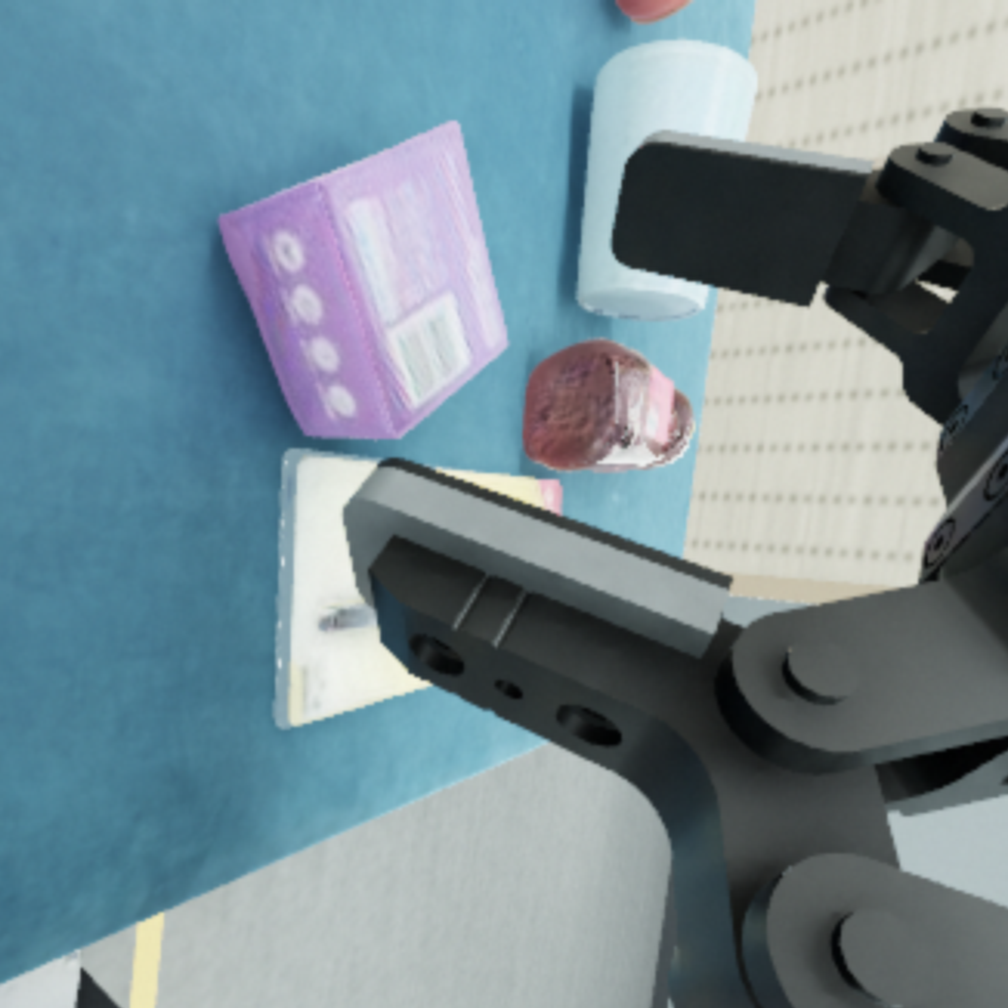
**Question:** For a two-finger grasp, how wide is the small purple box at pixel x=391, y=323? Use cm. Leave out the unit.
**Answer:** 7.7

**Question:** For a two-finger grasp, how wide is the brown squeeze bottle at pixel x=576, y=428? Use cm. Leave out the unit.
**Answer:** 6.3

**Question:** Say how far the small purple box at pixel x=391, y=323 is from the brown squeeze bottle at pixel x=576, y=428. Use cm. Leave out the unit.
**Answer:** 15.3

